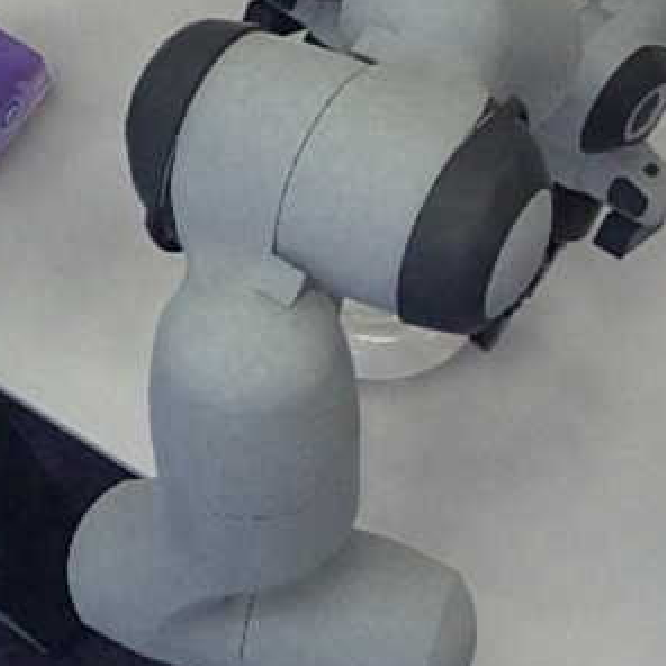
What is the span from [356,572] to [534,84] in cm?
30.7

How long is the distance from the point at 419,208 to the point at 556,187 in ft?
1.699

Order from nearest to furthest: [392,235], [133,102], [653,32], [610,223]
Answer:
[392,235] → [133,102] → [653,32] → [610,223]

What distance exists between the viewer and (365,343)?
1.364 meters

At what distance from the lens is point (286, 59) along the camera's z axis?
800 millimetres

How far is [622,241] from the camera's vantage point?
1.237m

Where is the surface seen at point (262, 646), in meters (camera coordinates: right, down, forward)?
(-0.042, 0.184, 0.990)

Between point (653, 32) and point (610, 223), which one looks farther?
point (610, 223)

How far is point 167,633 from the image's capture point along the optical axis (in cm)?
99.5

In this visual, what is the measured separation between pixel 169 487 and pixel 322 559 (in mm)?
98

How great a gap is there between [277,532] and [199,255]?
15.2 cm

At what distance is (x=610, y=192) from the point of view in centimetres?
124.0

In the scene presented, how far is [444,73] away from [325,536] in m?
0.254

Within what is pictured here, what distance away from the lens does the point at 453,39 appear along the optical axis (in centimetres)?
81.9

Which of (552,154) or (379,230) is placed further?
(552,154)

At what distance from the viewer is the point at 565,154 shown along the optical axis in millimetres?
1239

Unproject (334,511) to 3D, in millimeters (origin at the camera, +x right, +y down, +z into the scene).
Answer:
(1, 93, 882)

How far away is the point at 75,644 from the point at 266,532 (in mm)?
1343

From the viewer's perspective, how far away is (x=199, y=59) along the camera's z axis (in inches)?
31.62

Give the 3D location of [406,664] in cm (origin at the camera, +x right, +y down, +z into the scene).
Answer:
(4.2, 19.1, 97.7)

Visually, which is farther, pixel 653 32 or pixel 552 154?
pixel 552 154

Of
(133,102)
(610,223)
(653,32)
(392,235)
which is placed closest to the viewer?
(392,235)

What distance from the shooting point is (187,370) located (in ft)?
2.600
